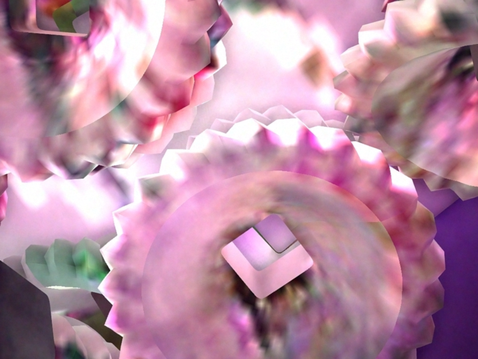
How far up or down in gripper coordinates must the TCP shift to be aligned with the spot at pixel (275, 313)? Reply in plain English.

Move the gripper 0.4 inches down.

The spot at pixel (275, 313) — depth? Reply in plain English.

Close to 4.3 inches.

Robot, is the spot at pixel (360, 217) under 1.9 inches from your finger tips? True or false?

true

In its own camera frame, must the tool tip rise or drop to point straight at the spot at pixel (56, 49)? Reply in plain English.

Needs to go up.

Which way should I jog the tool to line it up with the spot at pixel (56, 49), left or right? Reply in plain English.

Hmm, left.

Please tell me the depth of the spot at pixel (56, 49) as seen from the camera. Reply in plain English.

Depth: 3.8 inches.

